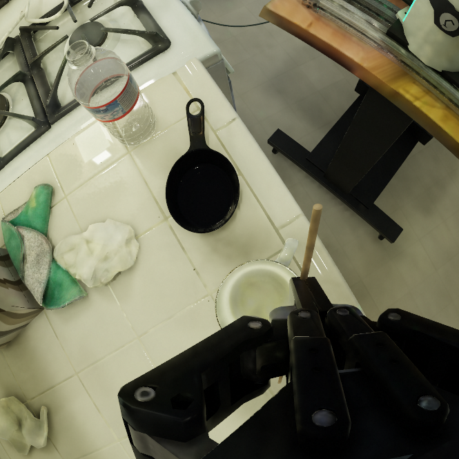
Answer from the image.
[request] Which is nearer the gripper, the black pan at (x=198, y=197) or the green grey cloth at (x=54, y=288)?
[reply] the black pan
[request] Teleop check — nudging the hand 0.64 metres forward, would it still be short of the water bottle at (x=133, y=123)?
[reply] no
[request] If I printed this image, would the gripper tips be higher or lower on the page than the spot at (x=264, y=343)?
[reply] higher
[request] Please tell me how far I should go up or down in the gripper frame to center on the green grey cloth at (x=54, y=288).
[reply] 0.108 metres down
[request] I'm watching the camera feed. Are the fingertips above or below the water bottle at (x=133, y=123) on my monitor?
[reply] below
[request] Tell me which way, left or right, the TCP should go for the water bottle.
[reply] left
